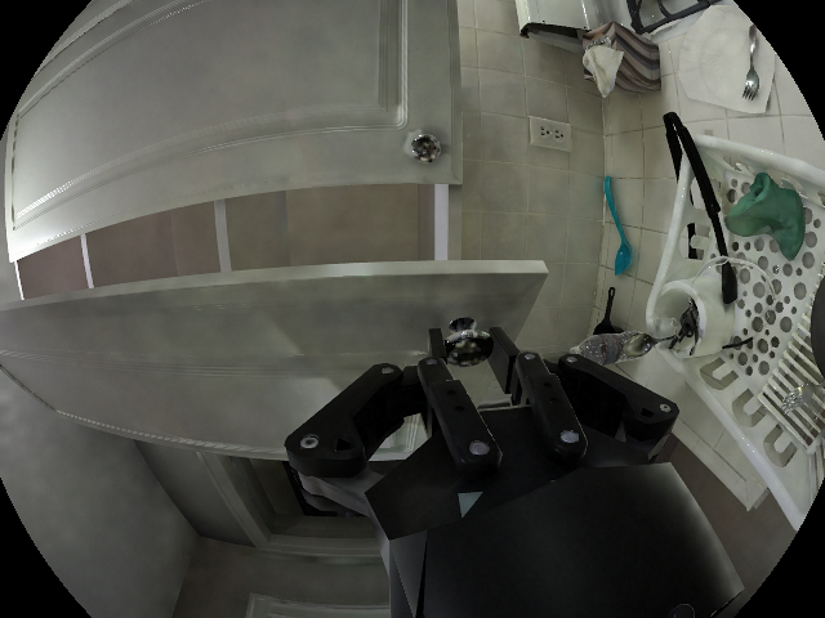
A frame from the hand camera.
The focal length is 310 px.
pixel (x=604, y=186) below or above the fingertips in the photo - Above
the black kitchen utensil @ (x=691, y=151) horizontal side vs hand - Right
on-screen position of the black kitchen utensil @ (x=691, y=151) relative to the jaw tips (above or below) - Above
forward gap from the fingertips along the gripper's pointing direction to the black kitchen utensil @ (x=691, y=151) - 6.0 inches
